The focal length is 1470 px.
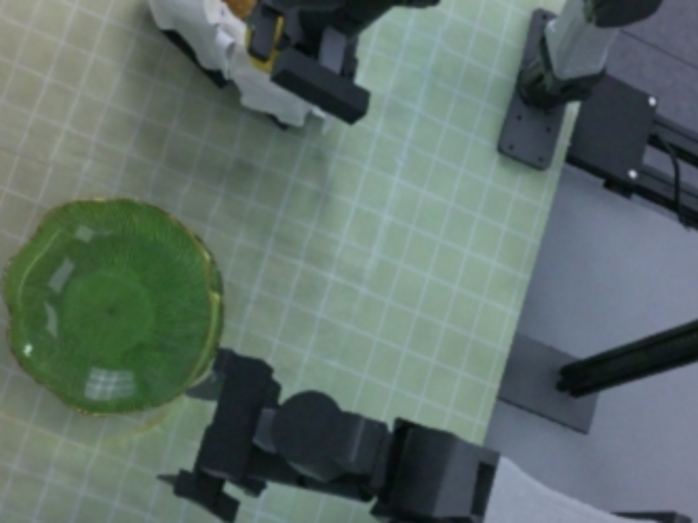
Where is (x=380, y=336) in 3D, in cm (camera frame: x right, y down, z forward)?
(3.6, 8.4, 165.9)

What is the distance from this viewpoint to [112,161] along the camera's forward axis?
1603 millimetres

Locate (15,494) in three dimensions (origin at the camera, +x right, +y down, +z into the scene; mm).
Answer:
(-336, 235, 1490)

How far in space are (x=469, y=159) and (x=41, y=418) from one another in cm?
58.7

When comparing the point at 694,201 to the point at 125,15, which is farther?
the point at 694,201

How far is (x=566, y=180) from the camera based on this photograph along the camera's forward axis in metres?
1.823

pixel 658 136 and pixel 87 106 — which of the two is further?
pixel 658 136

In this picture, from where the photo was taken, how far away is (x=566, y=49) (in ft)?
5.186

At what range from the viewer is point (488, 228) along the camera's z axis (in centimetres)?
173.5

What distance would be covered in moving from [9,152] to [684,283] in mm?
841

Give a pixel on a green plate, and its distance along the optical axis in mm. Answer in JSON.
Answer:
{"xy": [146, 279], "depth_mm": 1580}

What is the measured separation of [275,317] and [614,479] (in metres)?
0.464

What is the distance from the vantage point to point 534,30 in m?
1.804

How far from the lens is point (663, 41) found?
9.184ft

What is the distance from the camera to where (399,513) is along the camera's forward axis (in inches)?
43.81

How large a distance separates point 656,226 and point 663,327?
130 mm

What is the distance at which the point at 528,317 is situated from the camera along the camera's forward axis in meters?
1.762
